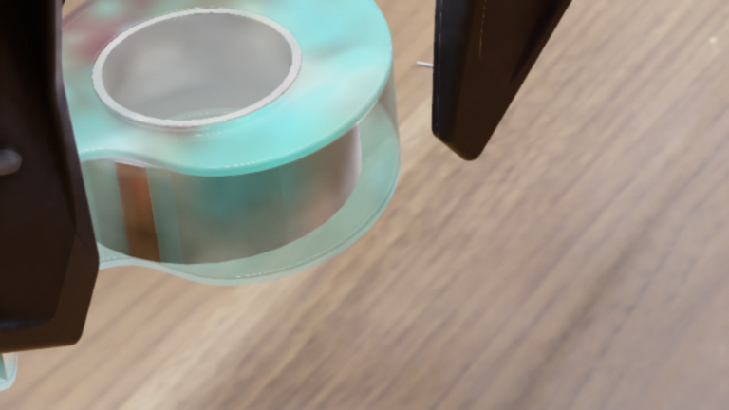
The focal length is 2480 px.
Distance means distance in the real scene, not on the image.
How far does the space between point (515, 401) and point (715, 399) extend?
3.7 cm

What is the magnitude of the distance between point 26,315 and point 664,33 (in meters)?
0.28

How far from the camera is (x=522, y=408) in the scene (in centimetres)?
46.2

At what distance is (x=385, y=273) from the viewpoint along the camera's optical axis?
0.50 metres

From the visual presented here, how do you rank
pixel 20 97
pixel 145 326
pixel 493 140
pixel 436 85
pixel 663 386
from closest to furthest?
pixel 20 97, pixel 436 85, pixel 663 386, pixel 145 326, pixel 493 140

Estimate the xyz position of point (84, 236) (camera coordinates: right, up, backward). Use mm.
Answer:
(-36, -4, -318)

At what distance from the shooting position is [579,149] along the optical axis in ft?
1.73

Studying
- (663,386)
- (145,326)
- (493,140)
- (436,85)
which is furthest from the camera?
(493,140)

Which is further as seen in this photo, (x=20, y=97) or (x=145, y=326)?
(x=145, y=326)

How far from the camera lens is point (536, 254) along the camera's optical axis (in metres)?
0.50

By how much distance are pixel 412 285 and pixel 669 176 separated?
2.45 inches

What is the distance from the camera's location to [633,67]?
1.811 ft

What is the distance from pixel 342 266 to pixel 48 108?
0.21m

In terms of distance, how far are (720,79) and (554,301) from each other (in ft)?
0.28

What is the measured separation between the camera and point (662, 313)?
0.48 metres

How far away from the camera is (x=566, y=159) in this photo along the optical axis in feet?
1.73

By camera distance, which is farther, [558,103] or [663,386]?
[558,103]

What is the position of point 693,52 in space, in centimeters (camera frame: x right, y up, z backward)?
(7.4, 3.4, -55.4)

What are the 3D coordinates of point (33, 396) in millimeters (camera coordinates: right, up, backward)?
(-64, -37, -480)

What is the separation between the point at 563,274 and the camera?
19.44 inches

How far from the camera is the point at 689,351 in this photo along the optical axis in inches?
18.53

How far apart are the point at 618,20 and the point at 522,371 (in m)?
0.13

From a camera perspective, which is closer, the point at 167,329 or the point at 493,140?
the point at 167,329
